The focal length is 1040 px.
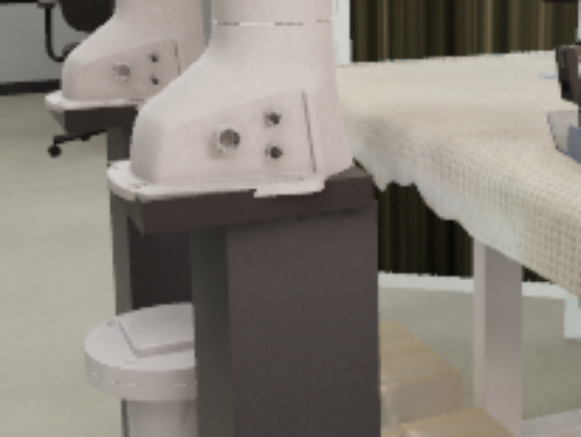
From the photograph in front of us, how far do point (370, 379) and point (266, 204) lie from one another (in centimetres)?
20.7

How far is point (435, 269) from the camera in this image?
102.08 inches

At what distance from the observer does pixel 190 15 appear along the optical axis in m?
1.374

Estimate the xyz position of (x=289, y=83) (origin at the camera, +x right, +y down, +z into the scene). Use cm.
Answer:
(-0.1, -11.7, 89.7)

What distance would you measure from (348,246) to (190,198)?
158 millimetres

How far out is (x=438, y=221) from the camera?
2548 millimetres

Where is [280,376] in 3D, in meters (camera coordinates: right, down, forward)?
(-0.008, 0.138, 0.953)

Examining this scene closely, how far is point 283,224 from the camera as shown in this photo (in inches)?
36.17

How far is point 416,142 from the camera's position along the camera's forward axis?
1.256 meters

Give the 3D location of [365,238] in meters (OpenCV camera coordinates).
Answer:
(0.068, 0.017, 0.948)

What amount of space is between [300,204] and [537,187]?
24.5 cm

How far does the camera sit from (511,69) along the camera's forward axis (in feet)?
5.817

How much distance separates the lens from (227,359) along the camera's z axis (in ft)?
3.110

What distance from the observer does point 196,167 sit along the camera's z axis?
2.945 feet

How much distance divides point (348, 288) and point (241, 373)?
119mm

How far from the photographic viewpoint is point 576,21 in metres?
2.317
